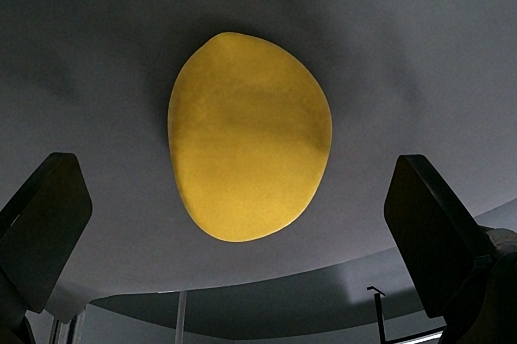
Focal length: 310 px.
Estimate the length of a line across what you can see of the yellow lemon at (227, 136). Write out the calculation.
Actual size ≈ 4.5 cm
Endpoints: (168, 136), (331, 136)
Size in pixels = 331 - 168 = 163 px
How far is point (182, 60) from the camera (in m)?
0.104
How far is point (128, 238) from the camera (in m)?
0.215
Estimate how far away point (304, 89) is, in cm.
7.7
